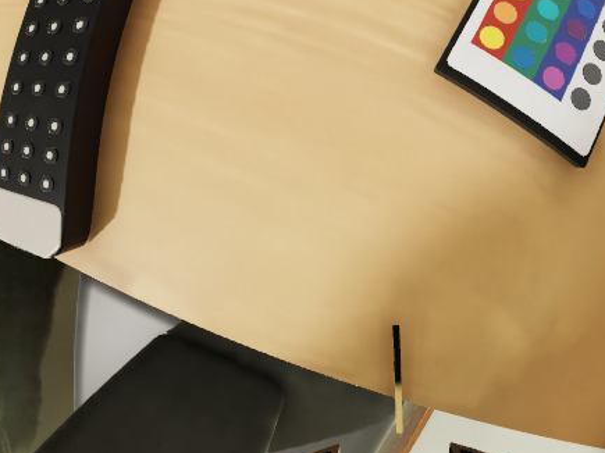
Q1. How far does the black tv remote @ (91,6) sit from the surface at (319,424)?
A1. 45.5 cm

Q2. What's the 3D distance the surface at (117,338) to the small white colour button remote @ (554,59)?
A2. 51.5 cm

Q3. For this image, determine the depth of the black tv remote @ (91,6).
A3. 10.3 cm

